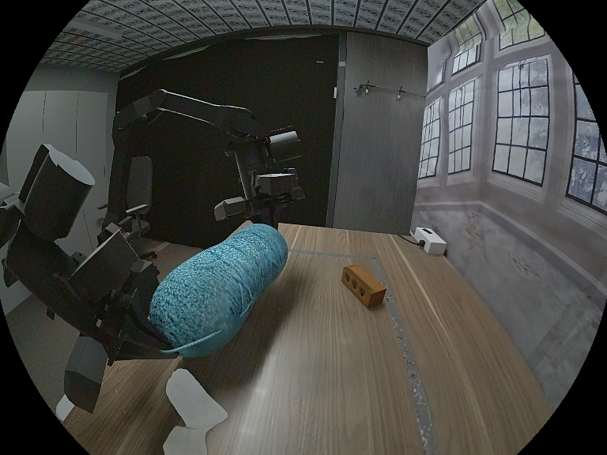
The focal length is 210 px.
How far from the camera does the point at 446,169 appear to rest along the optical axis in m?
0.64

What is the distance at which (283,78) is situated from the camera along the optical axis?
5.190 feet

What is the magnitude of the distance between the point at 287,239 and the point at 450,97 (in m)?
0.77

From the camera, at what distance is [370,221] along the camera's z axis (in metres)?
2.02

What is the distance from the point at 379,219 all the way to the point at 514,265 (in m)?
1.74

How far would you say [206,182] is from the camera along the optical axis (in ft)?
6.56

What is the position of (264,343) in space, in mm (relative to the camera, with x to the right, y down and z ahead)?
(-62, 182, 301)

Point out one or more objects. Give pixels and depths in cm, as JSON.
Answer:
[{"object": "white bandage", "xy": [207, 415], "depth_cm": 17.0}, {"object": "white power outlet box", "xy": [427, 235], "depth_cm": 66.9}, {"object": "orange brown block", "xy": [363, 281], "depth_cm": 41.2}]

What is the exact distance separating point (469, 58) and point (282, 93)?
1.57 metres

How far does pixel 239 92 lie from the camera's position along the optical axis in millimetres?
1673

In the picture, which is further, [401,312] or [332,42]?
[332,42]

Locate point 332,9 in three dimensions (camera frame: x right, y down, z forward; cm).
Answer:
(23.0, -174.3, 106.5)

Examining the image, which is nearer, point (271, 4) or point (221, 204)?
point (221, 204)

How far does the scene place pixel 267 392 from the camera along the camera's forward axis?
8.59 inches

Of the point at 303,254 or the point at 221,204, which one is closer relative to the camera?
the point at 221,204

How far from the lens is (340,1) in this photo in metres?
0.94

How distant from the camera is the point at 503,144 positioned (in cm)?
31.2

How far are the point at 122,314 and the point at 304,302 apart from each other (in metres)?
0.32
